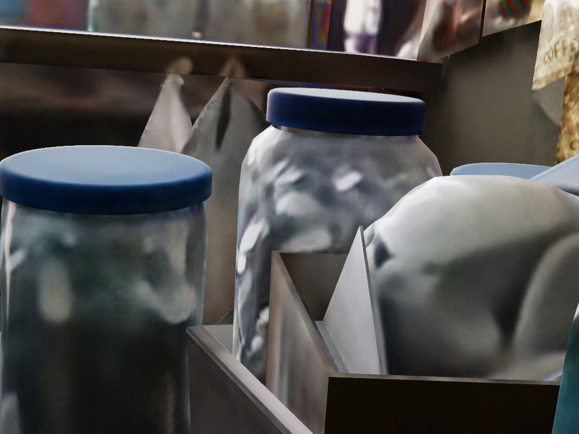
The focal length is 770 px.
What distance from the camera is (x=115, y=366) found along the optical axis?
1.203 feet

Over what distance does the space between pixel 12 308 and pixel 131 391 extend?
0.07 m

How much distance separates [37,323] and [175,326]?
2.52 inches

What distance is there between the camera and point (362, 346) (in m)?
0.29

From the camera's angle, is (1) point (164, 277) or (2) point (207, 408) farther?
(1) point (164, 277)

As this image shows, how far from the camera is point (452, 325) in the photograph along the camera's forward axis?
28.3cm

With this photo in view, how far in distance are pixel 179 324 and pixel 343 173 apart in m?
0.11

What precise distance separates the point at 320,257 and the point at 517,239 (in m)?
0.12

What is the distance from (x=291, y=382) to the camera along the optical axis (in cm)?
31.6

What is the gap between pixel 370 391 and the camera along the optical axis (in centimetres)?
25.0

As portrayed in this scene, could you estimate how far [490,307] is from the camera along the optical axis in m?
0.28

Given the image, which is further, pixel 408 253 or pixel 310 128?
pixel 310 128

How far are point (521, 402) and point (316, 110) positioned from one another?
0.623 ft

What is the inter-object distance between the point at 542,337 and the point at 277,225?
6.33 inches

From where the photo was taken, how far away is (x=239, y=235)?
44.0 centimetres

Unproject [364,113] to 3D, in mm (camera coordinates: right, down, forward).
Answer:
(38, -53, 391)

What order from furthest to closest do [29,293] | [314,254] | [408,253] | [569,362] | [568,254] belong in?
[314,254] → [29,293] → [408,253] → [568,254] → [569,362]

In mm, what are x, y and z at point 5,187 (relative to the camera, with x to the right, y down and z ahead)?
(-131, -14, 355)

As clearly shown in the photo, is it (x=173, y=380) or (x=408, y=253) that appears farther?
(x=173, y=380)

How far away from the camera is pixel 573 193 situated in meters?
0.38

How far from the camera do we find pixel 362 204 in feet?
1.27

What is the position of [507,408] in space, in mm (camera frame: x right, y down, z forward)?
(74, 65, 259)

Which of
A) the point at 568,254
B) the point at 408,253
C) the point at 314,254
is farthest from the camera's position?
the point at 314,254
